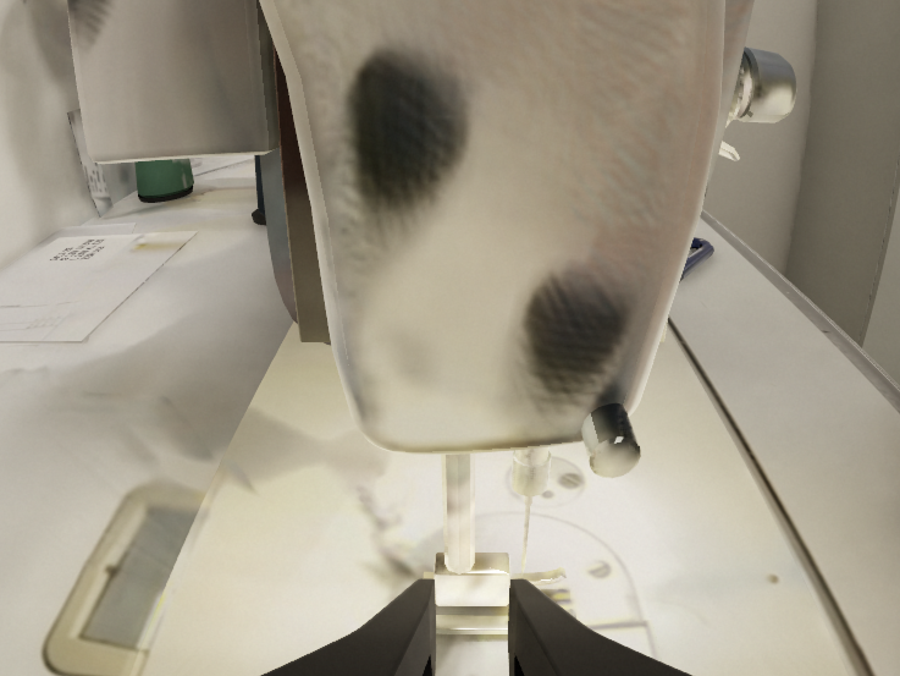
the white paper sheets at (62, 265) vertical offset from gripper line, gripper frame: up: 3.7 cm
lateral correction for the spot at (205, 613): left
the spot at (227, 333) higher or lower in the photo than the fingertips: higher
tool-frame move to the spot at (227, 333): left: 11.1 cm; up: 1.2 cm; forward: 17.9 cm
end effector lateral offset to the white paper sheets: left: 26.3 cm
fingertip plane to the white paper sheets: 26.2 cm
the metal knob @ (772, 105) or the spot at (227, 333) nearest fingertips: the metal knob @ (772, 105)
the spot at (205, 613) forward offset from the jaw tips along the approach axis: 3.0 cm
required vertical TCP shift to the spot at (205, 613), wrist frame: down: 2.9 cm
